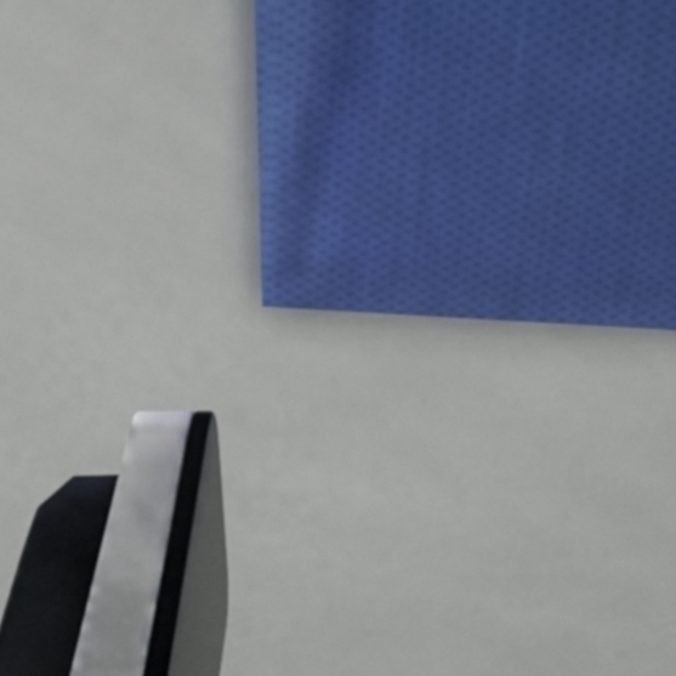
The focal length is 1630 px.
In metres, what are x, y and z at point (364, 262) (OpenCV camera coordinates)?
(0.004, -0.012, 0.269)

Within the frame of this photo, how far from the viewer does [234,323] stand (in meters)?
0.279

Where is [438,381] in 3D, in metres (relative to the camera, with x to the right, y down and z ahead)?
(0.018, 0.008, 0.285)

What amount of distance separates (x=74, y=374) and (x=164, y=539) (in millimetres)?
170

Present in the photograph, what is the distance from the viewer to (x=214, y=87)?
0.258 metres

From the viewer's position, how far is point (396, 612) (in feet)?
1.020

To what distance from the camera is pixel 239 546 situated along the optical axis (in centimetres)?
30.3

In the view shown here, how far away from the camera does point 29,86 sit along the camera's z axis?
0.847 ft

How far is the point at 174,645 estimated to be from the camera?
0.108 metres

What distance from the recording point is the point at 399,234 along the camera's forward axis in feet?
0.874

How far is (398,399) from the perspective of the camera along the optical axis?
287 mm

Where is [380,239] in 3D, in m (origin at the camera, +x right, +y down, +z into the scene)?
(0.007, -0.016, 0.267)

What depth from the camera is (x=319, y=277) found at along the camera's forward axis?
0.270m
